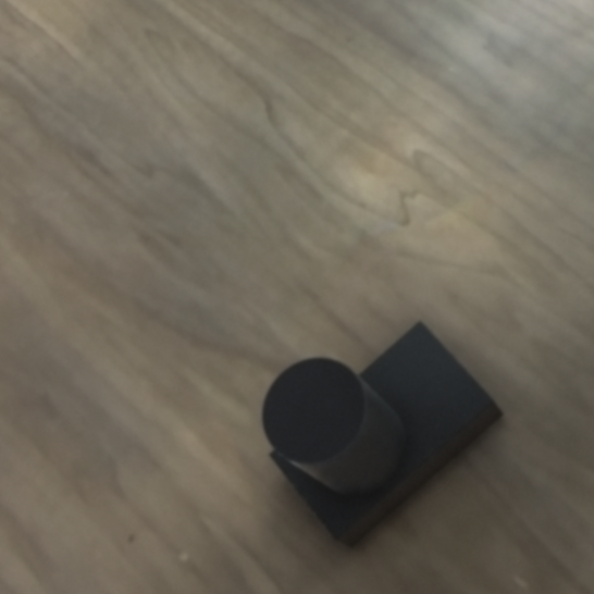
measured depth of the black peg (millimetres):
576
true width of the black peg (millimetres):
116
